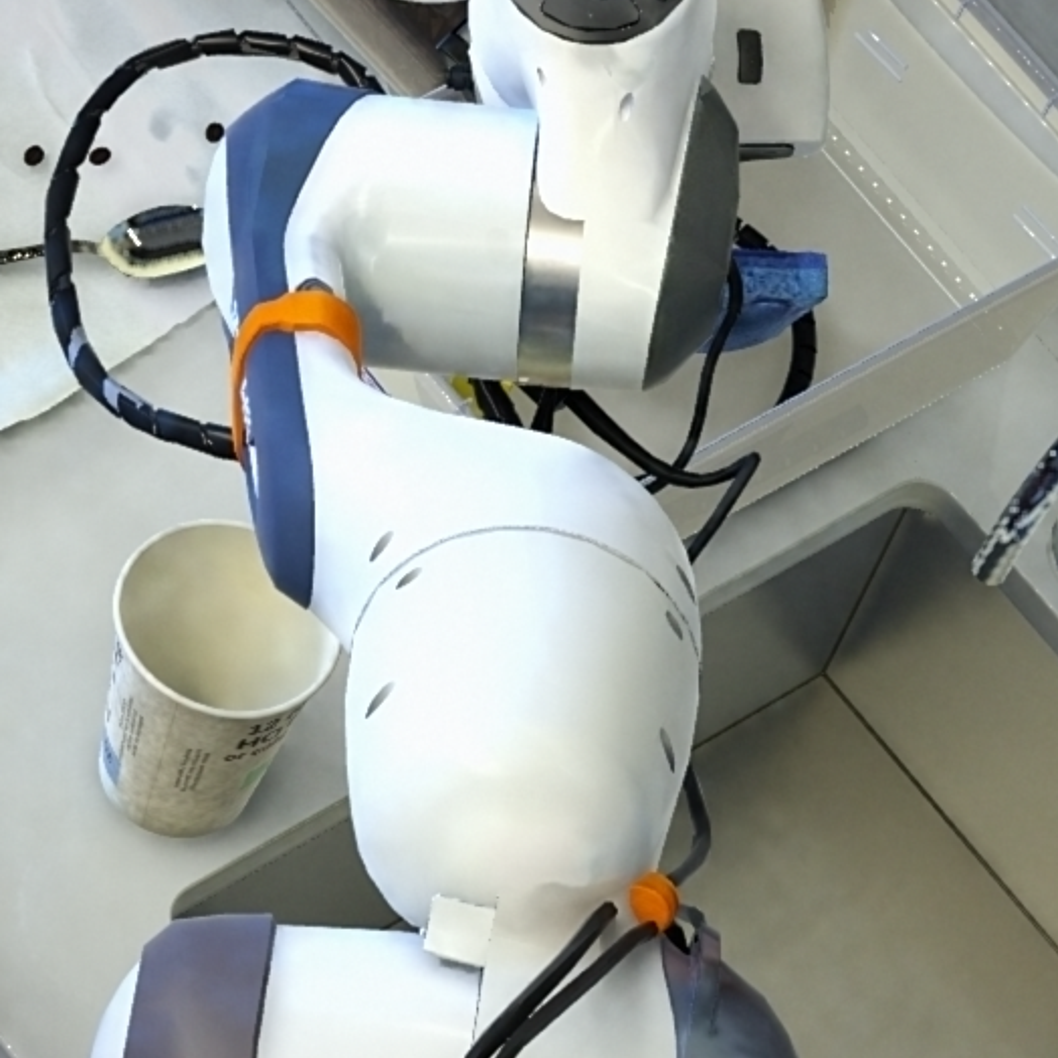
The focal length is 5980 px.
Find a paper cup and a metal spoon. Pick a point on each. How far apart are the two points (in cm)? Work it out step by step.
Paper cup: pixel (170, 746), depth ≈ 226.2 cm
Metal spoon: pixel (150, 233), depth ≈ 247.7 cm
Difference in the image plane ≈ 20.7 cm
Depth difference = 247.7 - 226.2 = 21.5 cm
Total distance = √(difference in the image plane² + depth difference²) = √(20.7² + 21.5²) = 29.8 cm
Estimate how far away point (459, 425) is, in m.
1.912
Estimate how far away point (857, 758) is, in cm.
263.5
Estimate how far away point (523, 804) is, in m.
1.775
